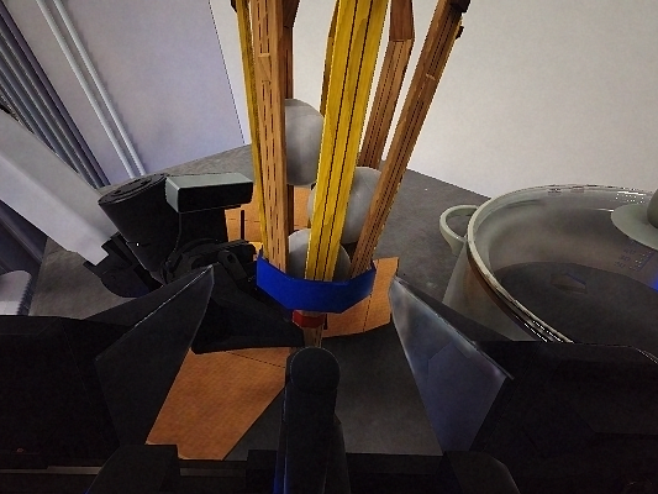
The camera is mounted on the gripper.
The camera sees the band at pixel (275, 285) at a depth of 5.2 inches.
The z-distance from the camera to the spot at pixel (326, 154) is 3.8 inches.
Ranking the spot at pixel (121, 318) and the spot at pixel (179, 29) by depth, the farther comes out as the spot at pixel (179, 29).
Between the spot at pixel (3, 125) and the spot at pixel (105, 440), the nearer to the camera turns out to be the spot at pixel (105, 440).
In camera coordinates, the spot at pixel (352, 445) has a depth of 9.9 inches.
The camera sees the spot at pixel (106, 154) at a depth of 48.8 inches.
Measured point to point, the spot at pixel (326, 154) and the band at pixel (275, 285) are 2.6 inches apart.
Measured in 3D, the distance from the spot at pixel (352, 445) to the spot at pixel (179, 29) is 64.1 inches.
